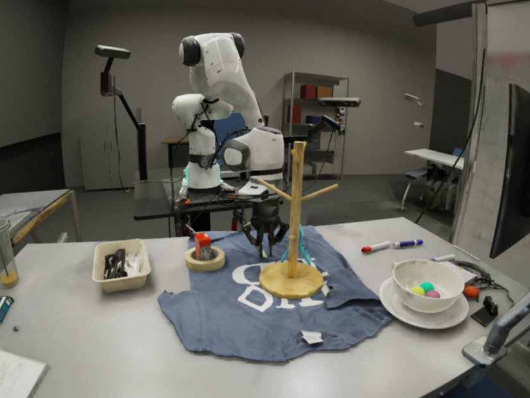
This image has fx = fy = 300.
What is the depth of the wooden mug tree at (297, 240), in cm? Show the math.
Actual size ~ 35.7 cm
Edges: (296, 141), (299, 299)
Apparent size = sqrt((299 - 296)**2 + (299 - 141)**2) = 158 px
Distance = focal length * actual size / apparent size = 300 * 35.7 / 158 = 67.8 cm
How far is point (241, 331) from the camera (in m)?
0.540
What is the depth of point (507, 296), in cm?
64.6
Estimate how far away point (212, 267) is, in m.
0.748
